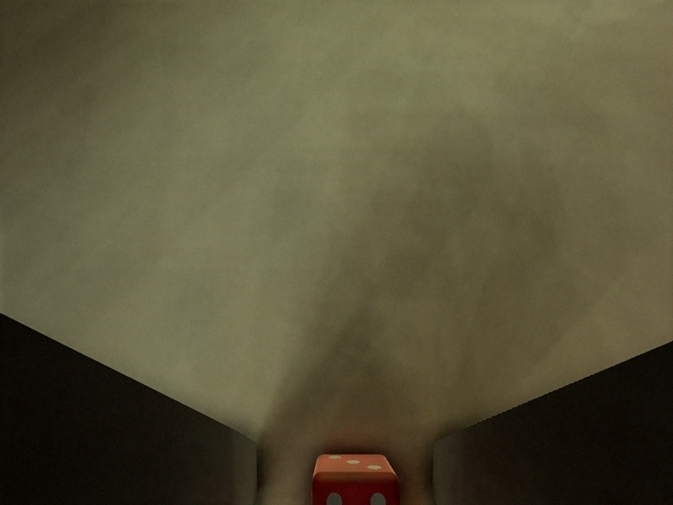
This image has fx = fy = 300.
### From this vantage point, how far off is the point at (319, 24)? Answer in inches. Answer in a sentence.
The camera sees the point at (319, 24) at a depth of 5.0 inches.

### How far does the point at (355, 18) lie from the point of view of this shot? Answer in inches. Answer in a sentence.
The estimated depth of the point at (355, 18) from the camera is 5.1 inches.

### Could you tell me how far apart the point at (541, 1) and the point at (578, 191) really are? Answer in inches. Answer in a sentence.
The direct distance between the point at (541, 1) and the point at (578, 191) works out to 4.0 inches.

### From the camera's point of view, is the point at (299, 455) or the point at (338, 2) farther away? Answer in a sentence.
Between the point at (338, 2) and the point at (299, 455), the one lying at greater depth is the point at (338, 2).

